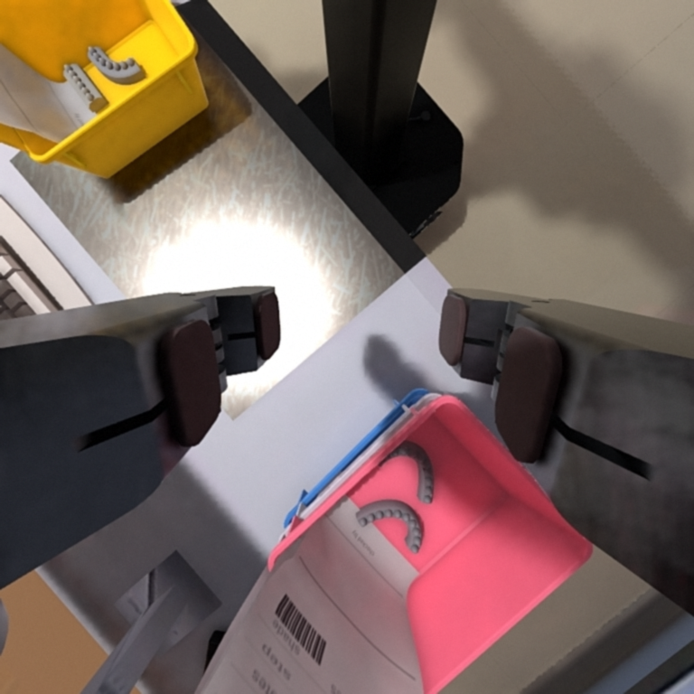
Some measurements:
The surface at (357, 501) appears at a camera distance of 26 centimetres.
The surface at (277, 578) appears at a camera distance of 18 centimetres.
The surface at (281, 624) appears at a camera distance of 17 centimetres.
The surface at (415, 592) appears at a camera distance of 25 centimetres.
